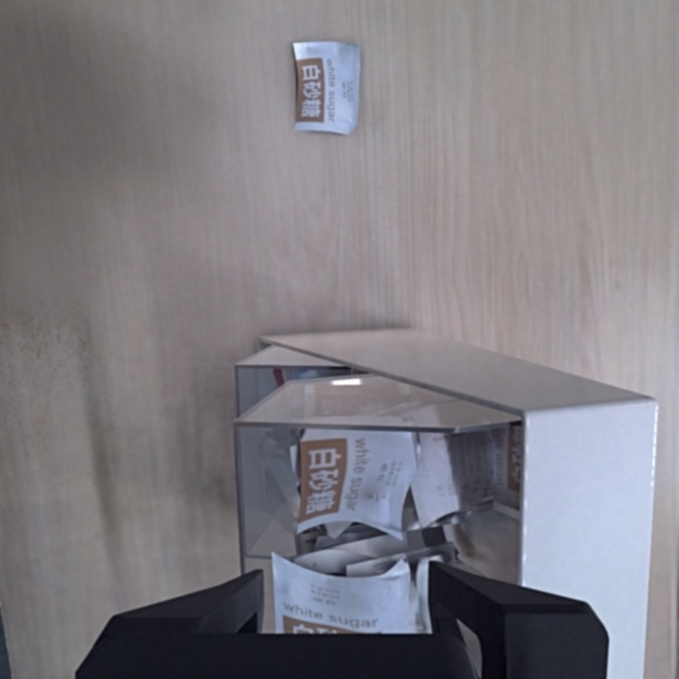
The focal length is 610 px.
* **closer: the spot at pixel <670, 58> or the spot at pixel <120, 498>:** The spot at pixel <120, 498>.
* **closer: the spot at pixel <306, 514> or the spot at pixel <265, 28>:** The spot at pixel <306, 514>.
* **the spot at pixel <81, 78> depth estimate:** 399 mm.
